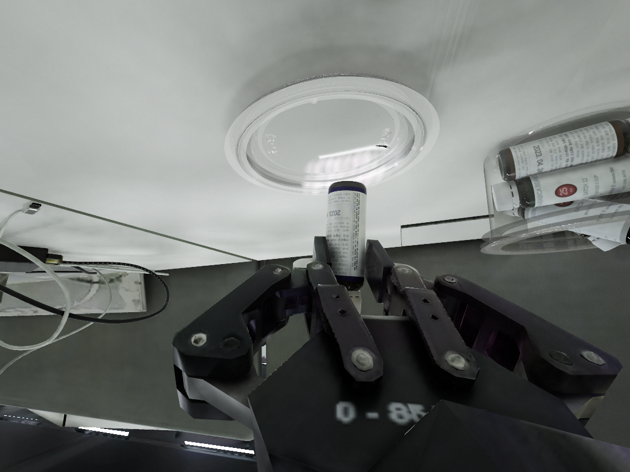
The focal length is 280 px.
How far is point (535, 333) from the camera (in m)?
0.092
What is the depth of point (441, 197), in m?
0.305
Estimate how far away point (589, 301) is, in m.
0.468
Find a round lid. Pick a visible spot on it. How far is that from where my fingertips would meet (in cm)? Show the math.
Where the fingertips would meet: pixel (343, 252), depth: about 17.4 cm
Round lid: pixel (335, 146), depth: about 19.3 cm
Forward = object depth - fingertip depth = 19.3 - 17.4 = 1.9 cm
Right of the fingertips: about -0.2 cm
Down from the fingertips: about -7.2 cm
Total distance = sqrt(forward^2 + right^2 + down^2) = sqrt(1.9^2 + (-0.2)^2 + (-7.2)^2) = 7.4 cm
